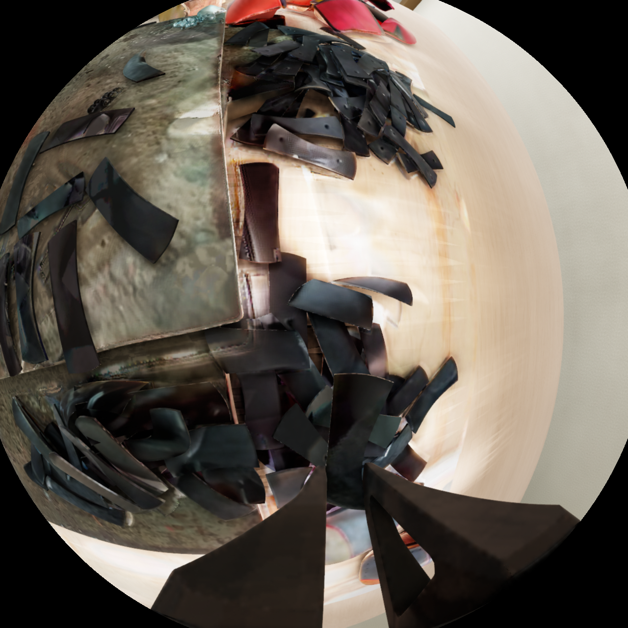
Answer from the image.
Prompt: Estimate the real-world distance between the point at [367, 393] and the dark strap at [58, 259]. Give it in inches.
Response: about 5.2 inches

Prompt: Less than 10 inches from the camera: is that where the point at [559, 248] is?
Response: no

Prompt: Camera-to-dark strap at [58, 259] range, in inches?
Response: about 2.0 inches

Prompt: Is the point at [222, 228] out past 6 inches from the camera?
Response: no

Prompt: Of the point at [288, 111] and the point at [367, 393], which sits deeper in the scene?
Response: the point at [288, 111]

Prompt: What's the 3D distance the point at [288, 111] to the point at [222, 228], in inches?
Response: about 4.1 inches

